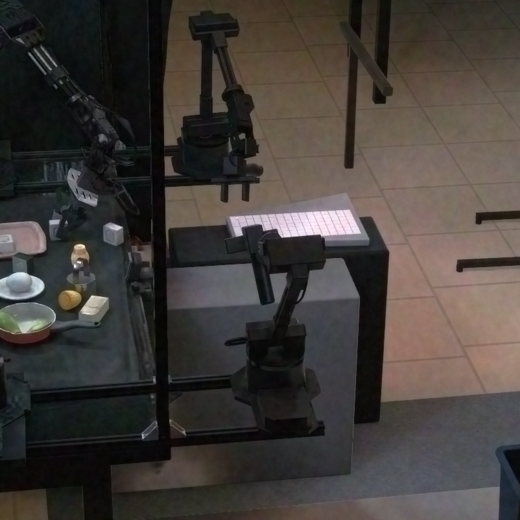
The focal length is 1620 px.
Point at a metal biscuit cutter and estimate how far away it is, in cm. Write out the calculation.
Position in the image: (83, 282)
Edge pixels: (66, 279), (95, 277)
Apparent size = √((95 − 66)² + (279 − 277)²) = 29 px
Physical size ≈ 5.5 cm
Depth = focal length × physical size / apparent size = 1620 × 5.5 / 29 = 307.2 cm
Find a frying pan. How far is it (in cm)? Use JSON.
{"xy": [37, 314], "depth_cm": 307.8}
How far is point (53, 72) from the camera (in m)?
3.29
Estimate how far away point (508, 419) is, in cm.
422.3
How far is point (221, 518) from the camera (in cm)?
262.5
